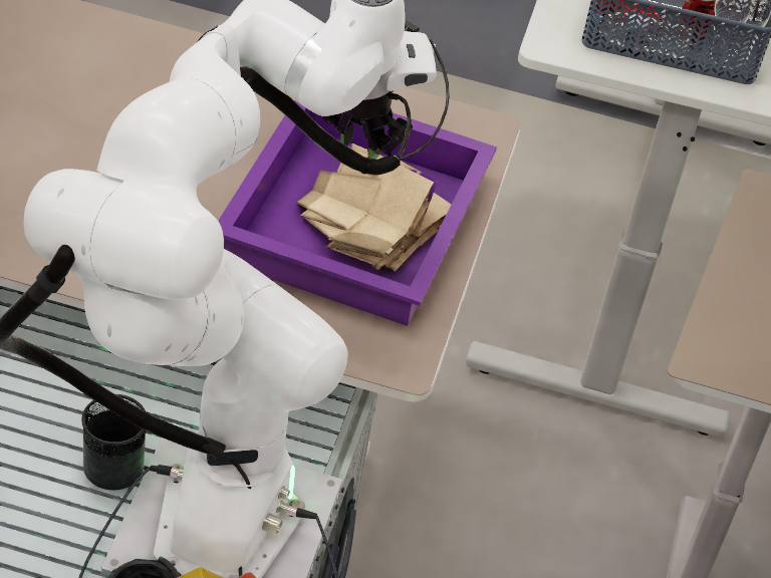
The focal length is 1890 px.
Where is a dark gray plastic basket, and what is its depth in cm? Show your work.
Position in the image: (703, 50)
Endpoints: (584, 26), (765, 51)
Size in the image = √((765 − 584)² + (51 − 26)²) = 183 px
Real size ≈ 28.9 cm
Distance = focal length × real size ÷ size in the image = 1890 × 28.9 ÷ 183 = 298.5 cm
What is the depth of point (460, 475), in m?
3.517
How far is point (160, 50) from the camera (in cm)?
292.4
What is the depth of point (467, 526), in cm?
343.6
